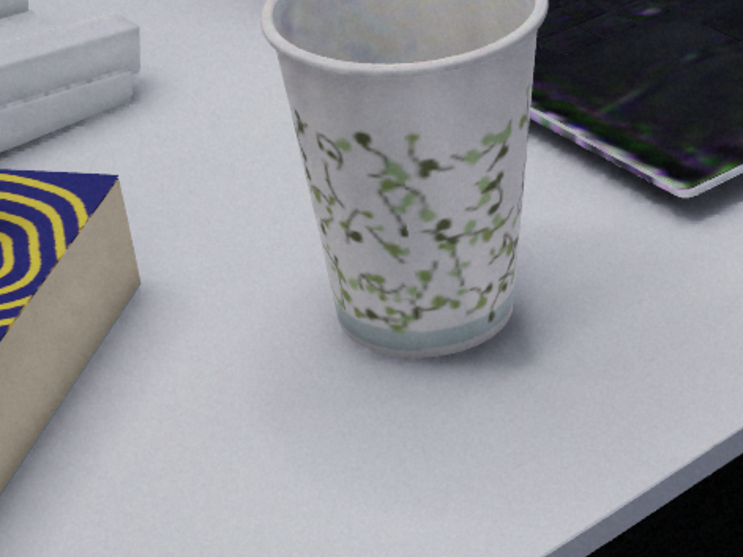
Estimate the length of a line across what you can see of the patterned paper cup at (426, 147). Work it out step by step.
True size ≈ 7.3 cm
Opposite edges: (306, 179), (529, 120)
Apparent size = √((529 - 306)² + (179 - 120)²) = 231 px
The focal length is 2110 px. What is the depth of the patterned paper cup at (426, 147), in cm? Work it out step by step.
Depth = focal length · true size / apparent size = 2110 · 7.3 / 231 = 66.7 cm
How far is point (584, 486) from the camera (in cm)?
62.8
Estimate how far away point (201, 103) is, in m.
0.864
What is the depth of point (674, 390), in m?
0.667
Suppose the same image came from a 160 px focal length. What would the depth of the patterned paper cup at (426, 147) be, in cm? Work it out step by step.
Depth = focal length · true size / apparent size = 160 · 7.3 / 231 = 5.1 cm
